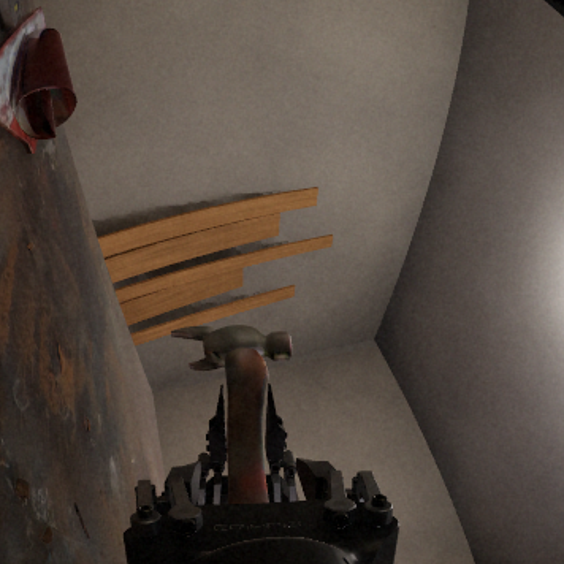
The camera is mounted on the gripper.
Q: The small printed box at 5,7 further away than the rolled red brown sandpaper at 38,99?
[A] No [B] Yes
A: [A]
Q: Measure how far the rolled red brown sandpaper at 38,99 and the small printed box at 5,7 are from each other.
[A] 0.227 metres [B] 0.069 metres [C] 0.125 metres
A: [C]
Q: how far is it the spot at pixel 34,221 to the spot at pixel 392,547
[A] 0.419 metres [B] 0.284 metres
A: [A]
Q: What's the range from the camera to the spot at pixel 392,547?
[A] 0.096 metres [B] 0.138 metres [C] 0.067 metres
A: [A]
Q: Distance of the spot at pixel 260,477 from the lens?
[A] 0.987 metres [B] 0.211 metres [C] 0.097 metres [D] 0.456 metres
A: [B]
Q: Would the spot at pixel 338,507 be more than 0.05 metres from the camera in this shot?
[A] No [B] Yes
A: [B]
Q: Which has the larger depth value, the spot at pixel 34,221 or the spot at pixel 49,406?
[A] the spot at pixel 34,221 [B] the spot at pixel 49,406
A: [A]
